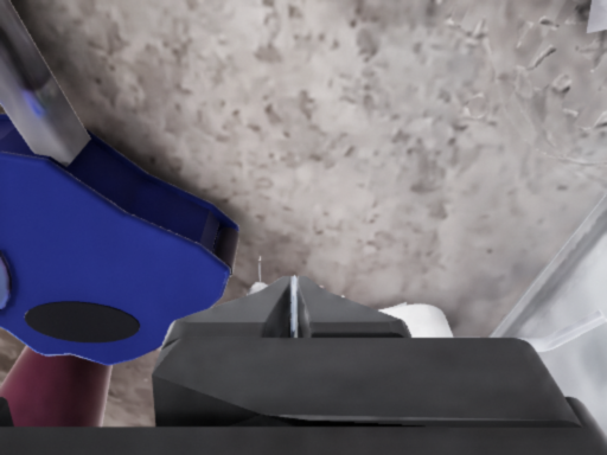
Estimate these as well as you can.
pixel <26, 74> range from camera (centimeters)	23.3
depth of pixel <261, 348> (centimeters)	10.3
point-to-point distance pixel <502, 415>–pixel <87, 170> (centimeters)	22.3
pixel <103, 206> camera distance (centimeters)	25.1
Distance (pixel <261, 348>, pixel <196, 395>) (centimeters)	1.4
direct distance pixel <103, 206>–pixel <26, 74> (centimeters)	6.2
